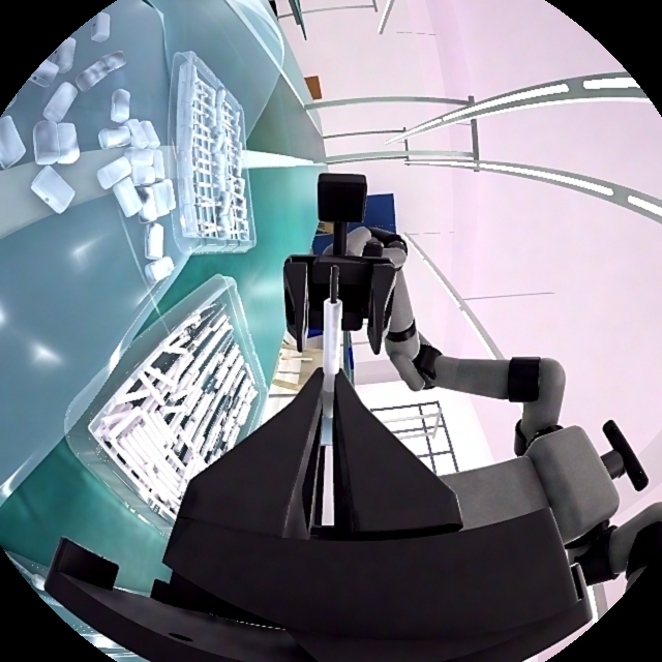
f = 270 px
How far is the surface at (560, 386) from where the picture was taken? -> about 34.6 cm
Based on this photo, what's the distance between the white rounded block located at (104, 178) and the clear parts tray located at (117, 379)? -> about 15.2 cm
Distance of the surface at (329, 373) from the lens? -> about 10.0 cm
